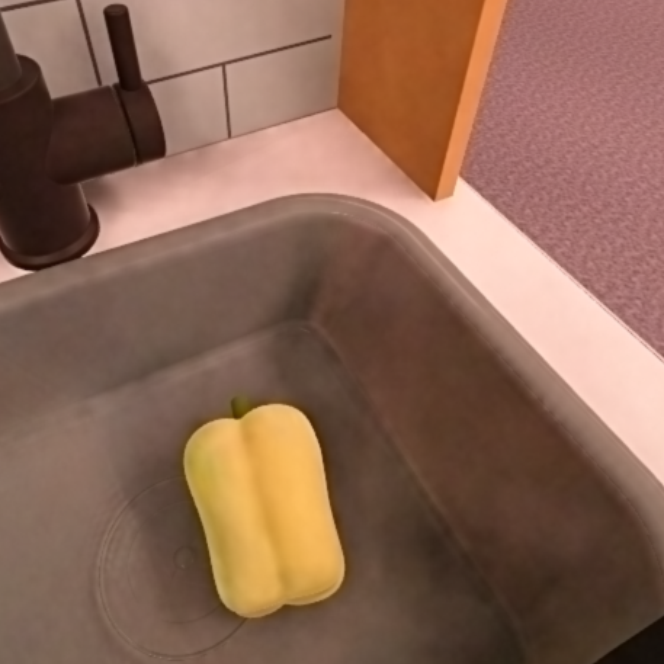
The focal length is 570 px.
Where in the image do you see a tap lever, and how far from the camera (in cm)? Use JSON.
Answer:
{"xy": [148, 127], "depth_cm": 17.6}

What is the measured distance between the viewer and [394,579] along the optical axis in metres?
0.21

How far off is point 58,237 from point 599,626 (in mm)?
194

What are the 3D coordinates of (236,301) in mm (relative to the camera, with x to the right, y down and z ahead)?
(-40, -13, 232)

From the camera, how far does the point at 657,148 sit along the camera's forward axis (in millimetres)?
1328

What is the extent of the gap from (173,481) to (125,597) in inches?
1.59

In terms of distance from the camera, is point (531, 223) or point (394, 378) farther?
point (531, 223)

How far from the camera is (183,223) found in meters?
0.21

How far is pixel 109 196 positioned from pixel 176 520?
0.13 m

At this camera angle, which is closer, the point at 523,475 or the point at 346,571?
the point at 523,475

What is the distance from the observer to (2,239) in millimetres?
193

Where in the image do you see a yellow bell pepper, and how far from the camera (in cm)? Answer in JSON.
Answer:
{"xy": [253, 516], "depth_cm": 17.7}

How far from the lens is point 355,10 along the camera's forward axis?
219 mm

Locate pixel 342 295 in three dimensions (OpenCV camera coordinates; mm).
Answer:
(4, -16, 241)

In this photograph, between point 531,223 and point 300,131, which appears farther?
point 531,223

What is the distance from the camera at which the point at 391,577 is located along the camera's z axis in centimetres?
20.9

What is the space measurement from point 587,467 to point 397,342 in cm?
7.6

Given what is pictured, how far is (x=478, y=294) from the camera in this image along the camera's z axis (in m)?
0.19

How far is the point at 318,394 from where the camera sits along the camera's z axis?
246 mm
